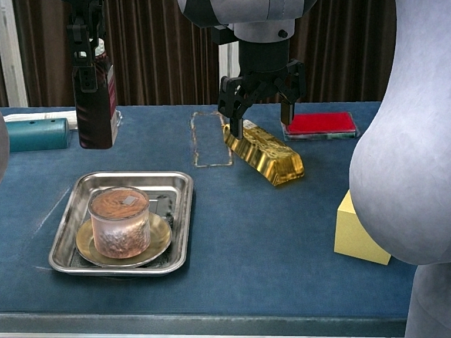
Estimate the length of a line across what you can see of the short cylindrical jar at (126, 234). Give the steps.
Physical span: about 7.7 cm
Edge pixels: (94, 238), (150, 232)
Span in the image = sqrt((150 - 94)^2 + (238 - 232)^2) = 56 px
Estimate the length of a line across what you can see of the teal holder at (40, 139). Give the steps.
Physical span: about 5.6 cm
Edge pixels: (36, 119), (38, 150)
Span in the image = sqrt((38 - 36)^2 + (150 - 119)^2) = 31 px
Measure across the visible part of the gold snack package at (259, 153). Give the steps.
Physical span: about 5.9 cm
Edge pixels: (250, 165), (274, 136)
Span in the image = sqrt((274 - 250)^2 + (165 - 136)^2) = 38 px
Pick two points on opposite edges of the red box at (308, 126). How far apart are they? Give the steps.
Physical span: about 12.4 cm
Edge pixels: (281, 128), (354, 125)
Span in the image = sqrt((354 - 281)^2 + (128 - 125)^2) = 73 px
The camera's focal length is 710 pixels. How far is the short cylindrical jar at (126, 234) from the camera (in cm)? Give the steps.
Depth = focal length * physical span / span in the image = 710 * 7.7 / 56 = 97.6 cm
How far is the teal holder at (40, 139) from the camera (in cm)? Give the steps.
Depth = focal length * physical span / span in the image = 710 * 5.6 / 31 = 128.3 cm
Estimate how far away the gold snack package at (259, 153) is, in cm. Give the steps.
Depth = focal length * physical span / span in the image = 710 * 5.9 / 38 = 110.2 cm
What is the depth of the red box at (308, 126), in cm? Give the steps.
Depth = focal length * physical span / span in the image = 710 * 12.4 / 73 = 120.6 cm
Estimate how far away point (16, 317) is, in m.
0.890
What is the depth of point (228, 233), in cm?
100.2
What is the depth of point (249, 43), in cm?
103.8
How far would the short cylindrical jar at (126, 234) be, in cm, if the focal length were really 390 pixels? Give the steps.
Depth = focal length * physical span / span in the image = 390 * 7.7 / 56 = 53.6 cm
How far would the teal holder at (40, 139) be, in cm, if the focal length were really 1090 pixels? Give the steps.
Depth = focal length * physical span / span in the image = 1090 * 5.6 / 31 = 196.9 cm
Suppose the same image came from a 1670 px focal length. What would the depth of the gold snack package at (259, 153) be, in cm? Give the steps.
Depth = focal length * physical span / span in the image = 1670 * 5.9 / 38 = 259.3 cm
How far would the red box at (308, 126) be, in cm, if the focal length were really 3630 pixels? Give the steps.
Depth = focal length * physical span / span in the image = 3630 * 12.4 / 73 = 616.6 cm
